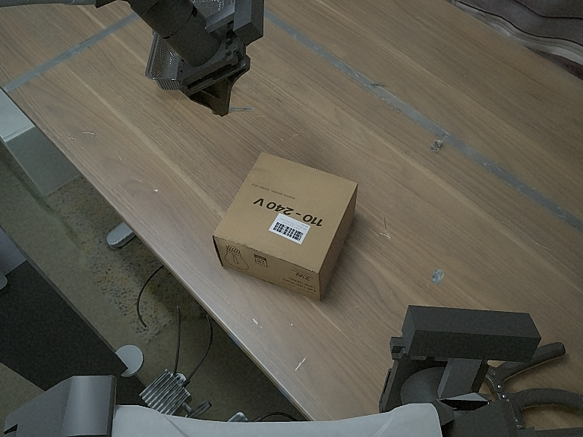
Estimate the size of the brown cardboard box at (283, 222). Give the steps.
Real size ≈ 17.3 cm
Opposite edges: (263, 280), (304, 165)
Size in pixels = √((304 - 263)² + (280 - 165)²) = 122 px
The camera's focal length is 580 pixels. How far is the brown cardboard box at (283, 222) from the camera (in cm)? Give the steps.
Distance = focal length × real size / size in pixels = 580 × 17.3 / 122 = 82.2 cm
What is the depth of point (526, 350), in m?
0.410
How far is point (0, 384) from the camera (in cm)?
164.3
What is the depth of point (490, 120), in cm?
96.4
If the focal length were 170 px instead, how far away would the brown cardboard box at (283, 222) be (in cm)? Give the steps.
Distance = focal length × real size / size in pixels = 170 × 17.3 / 122 = 24.1 cm
